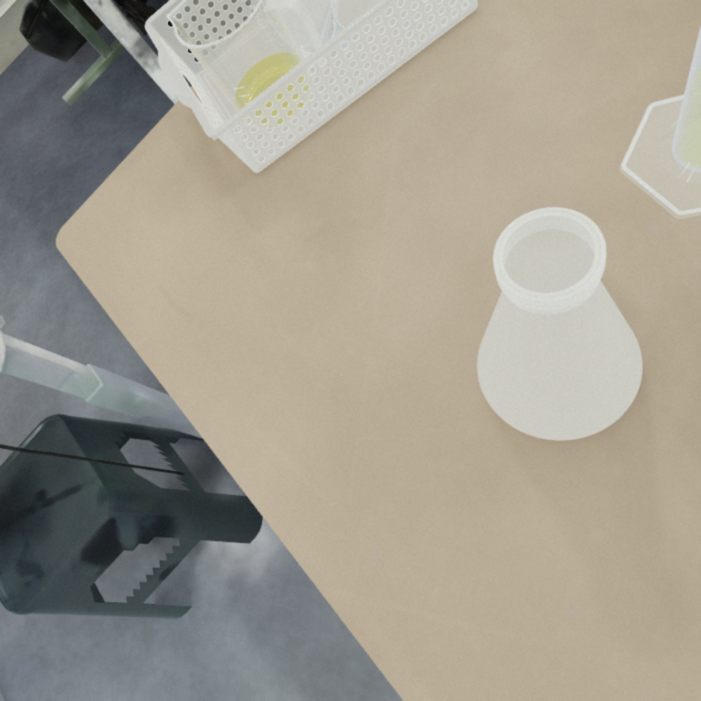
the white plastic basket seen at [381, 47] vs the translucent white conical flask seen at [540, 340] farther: the white plastic basket
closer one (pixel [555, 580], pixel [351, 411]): pixel [555, 580]
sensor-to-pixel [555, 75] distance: 463 millimetres
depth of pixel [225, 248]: 532 millimetres
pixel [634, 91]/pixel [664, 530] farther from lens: pixel [634, 91]
